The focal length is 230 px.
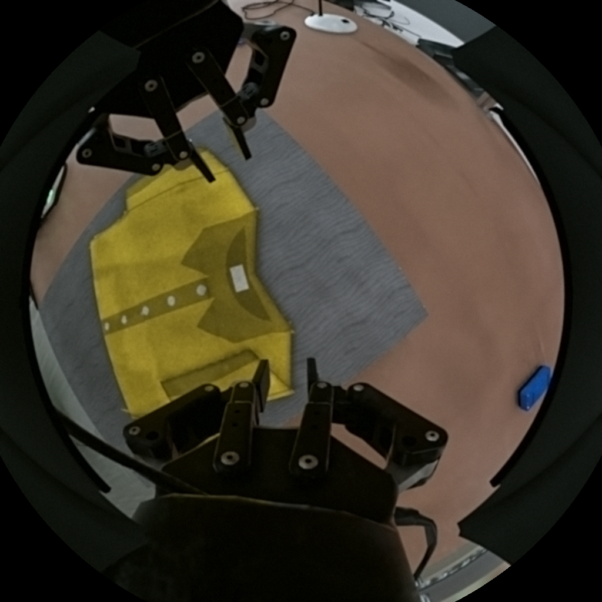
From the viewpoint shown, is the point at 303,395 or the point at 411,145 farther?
the point at 411,145

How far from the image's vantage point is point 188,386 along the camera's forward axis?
20.8cm

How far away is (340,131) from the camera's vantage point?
12.18 inches

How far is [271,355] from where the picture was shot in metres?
0.220

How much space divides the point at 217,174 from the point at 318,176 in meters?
0.108

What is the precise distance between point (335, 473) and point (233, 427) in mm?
41

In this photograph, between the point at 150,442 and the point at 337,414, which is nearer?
the point at 150,442

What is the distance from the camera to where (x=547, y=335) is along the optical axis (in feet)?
1.079

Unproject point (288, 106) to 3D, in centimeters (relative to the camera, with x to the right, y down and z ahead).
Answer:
(-2.1, -33.8, 30.6)

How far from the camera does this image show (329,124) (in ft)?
1.013

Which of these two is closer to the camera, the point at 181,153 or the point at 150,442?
the point at 150,442

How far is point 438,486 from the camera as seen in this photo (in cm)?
33.4

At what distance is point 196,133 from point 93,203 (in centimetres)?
29.9

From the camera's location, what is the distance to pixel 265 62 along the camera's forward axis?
0.081 m

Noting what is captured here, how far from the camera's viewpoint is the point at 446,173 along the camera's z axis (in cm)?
31.4

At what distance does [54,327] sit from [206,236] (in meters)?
0.319

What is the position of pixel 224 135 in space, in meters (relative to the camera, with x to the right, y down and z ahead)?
(-0.091, -0.197, 0.218)

